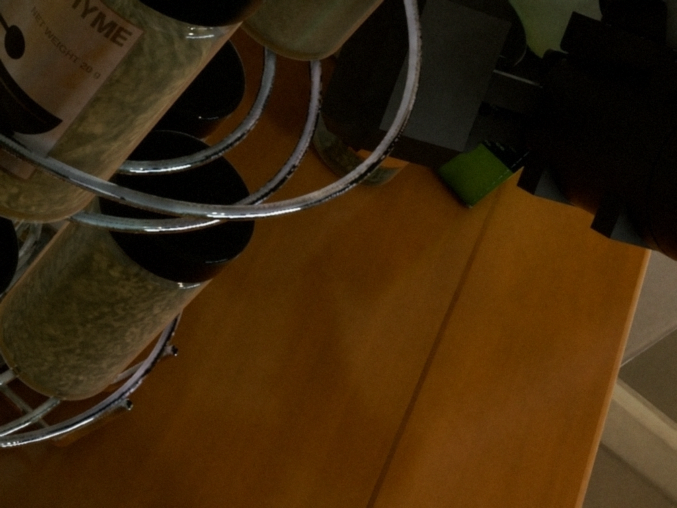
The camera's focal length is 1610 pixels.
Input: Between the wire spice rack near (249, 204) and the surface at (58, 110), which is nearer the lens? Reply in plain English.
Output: The surface at (58, 110) is closer to the camera.
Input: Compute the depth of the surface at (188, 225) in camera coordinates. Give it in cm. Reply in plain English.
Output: The camera is 39.4 cm from the surface at (188, 225).
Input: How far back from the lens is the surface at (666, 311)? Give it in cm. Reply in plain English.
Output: About 187.9 cm from the camera.
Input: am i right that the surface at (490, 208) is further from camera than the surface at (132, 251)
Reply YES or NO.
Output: YES
